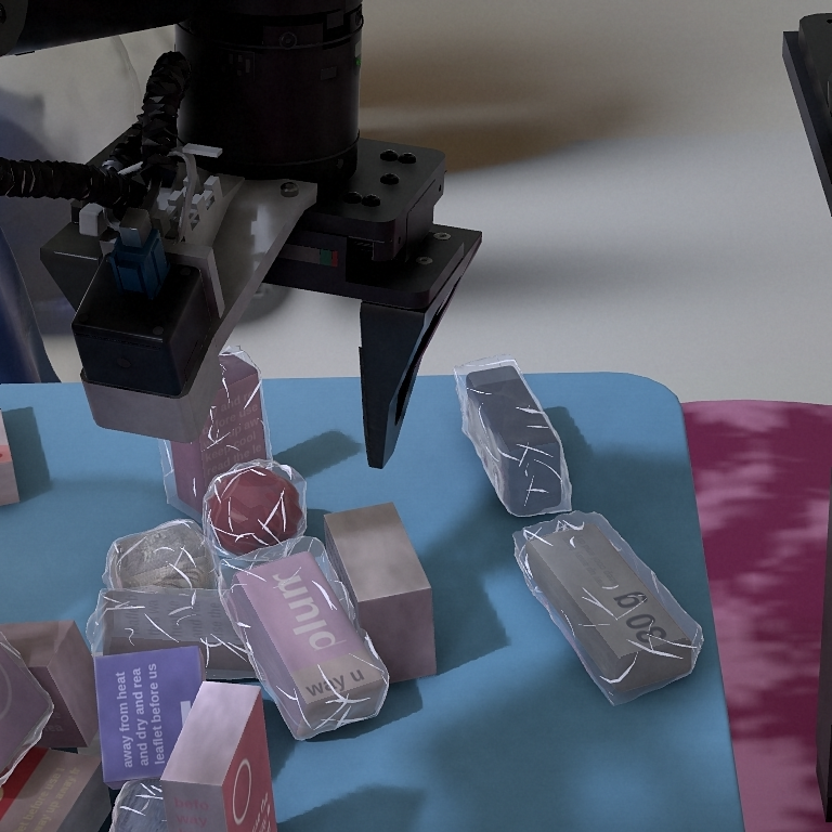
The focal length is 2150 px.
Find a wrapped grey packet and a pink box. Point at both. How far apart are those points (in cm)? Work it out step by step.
Wrapped grey packet: at (609, 616), depth ≈ 78.0 cm
Pink box: at (340, 670), depth ≈ 75.1 cm
Offset across the image ≈ 9.8 cm
Depth offset = 78.0 − 75.1 = 2.9 cm
Distance = √(offset across the image² + depth offset²) = √(9.8² + 2.9²) = 10.2 cm
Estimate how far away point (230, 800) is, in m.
0.65
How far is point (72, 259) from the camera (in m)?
0.67
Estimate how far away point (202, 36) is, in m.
0.63
